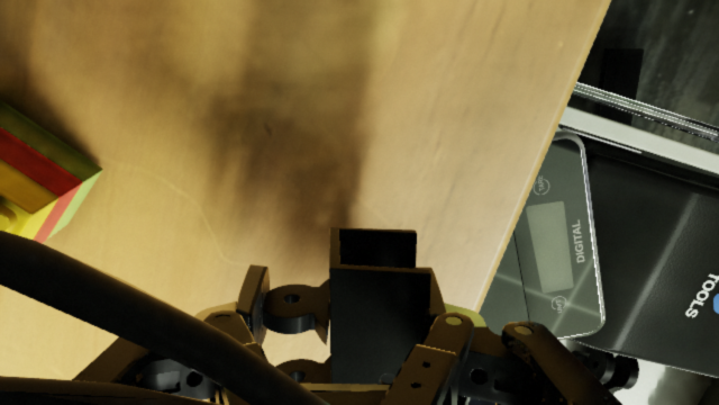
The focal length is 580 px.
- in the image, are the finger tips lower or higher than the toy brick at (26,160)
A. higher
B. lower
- B.
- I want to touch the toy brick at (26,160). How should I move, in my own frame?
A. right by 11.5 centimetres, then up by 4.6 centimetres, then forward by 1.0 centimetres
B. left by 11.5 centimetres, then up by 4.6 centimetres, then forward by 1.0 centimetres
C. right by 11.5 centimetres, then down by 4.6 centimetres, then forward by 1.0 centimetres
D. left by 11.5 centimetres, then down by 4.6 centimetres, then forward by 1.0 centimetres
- B.
